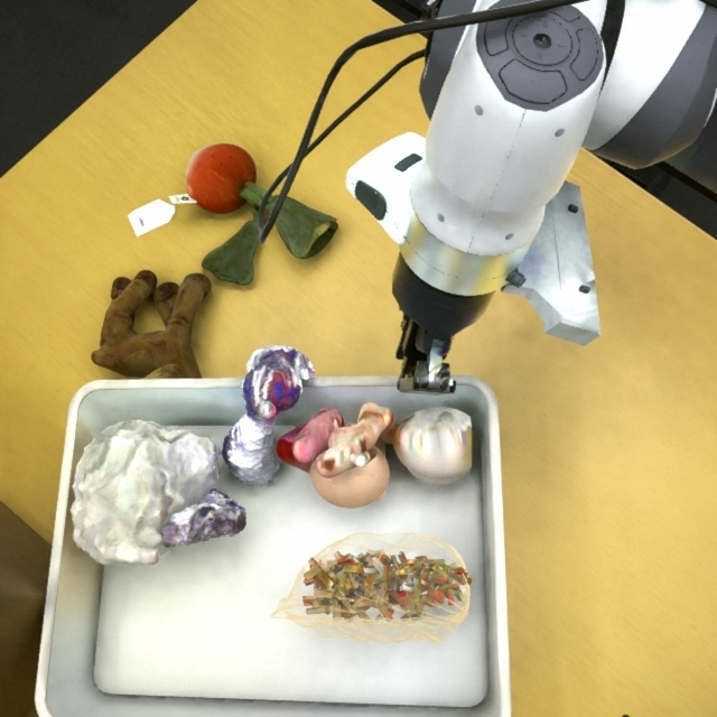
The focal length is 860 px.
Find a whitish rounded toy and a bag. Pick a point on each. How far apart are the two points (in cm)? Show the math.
Whitish rounded toy: at (431, 438), depth ≈ 71.6 cm
Bag: at (332, 596), depth ≈ 65.7 cm
Difference across the image ≈ 14.1 cm
Depth difference = 71.6 − 65.7 = 5.9 cm
Straight-line distance = √(difference across the image² + depth difference²) = √(14.1² + 5.9²) = 15.3 cm
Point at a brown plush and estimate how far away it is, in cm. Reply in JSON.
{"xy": [155, 354], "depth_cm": 89.2}
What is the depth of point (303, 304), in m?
0.96
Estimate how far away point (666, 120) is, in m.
0.52
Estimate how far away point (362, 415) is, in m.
0.72
